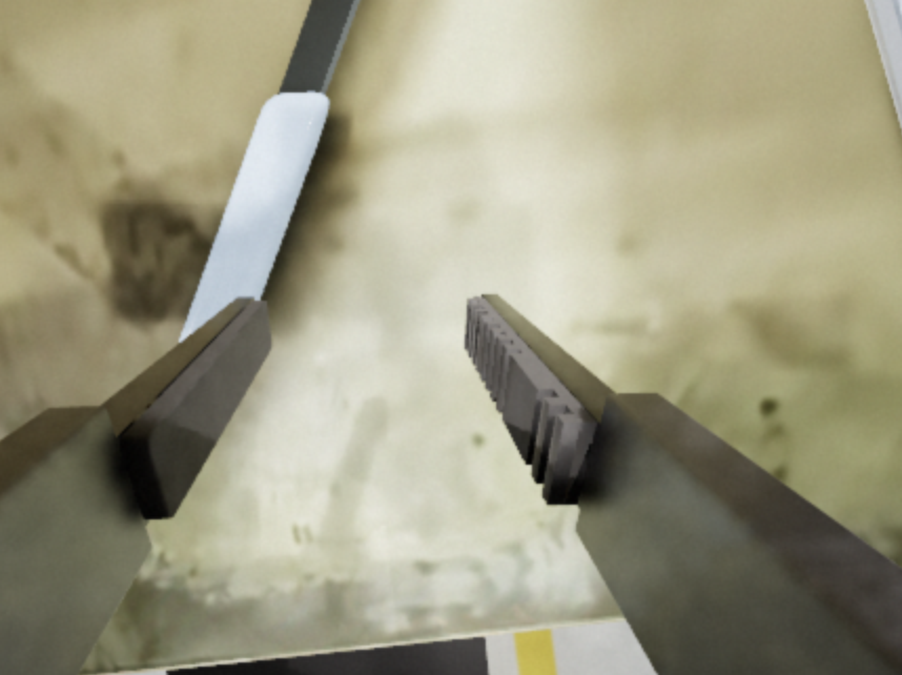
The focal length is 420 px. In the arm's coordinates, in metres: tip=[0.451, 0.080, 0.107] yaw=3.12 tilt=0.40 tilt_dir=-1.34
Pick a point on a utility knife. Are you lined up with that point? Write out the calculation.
Utility knife: pixel (312, 74)
Where the gripper would land: (391, 333)
Gap right in the picture ≈ -0.028 m
Gap up in the picture ≈ 0.099 m
Picture right, in the arm's axes = (cos(yaw), sin(yaw)) = (cos(3.12), sin(3.12)) = (-1.000, 0.022)
Picture up, in the arm's axes = (-sin(yaw), cos(yaw)) = (-0.022, -1.000)
Move = gap right × picture right + gap up × picture up = -0.028 × (-1.000, 0.022) + 0.099 × (-0.022, -1.000) = (0.026, -0.100) m
New position = tip + move = (0.451, 0.080) + (0.026, -0.100) = (0.477, -0.020) m
Distance to move = √(0.026² + (-0.100)²) = 0.103 m
Lined up (within 0.02 m)? 0.103 ≥ 0.02, so no
